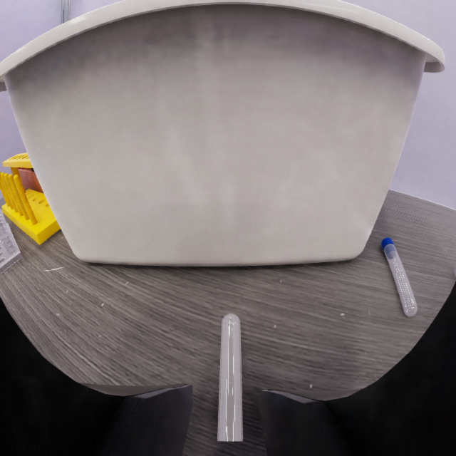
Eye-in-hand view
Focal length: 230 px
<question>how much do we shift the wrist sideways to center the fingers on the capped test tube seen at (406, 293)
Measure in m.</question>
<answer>0.138 right</answer>
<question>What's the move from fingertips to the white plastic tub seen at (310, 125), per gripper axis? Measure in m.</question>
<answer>0.044 right; 0.118 up; 0.036 forward</answer>
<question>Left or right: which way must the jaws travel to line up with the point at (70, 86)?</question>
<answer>left</answer>
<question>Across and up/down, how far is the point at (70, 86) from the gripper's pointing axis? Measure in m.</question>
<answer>0.085 left; 0.144 up</answer>
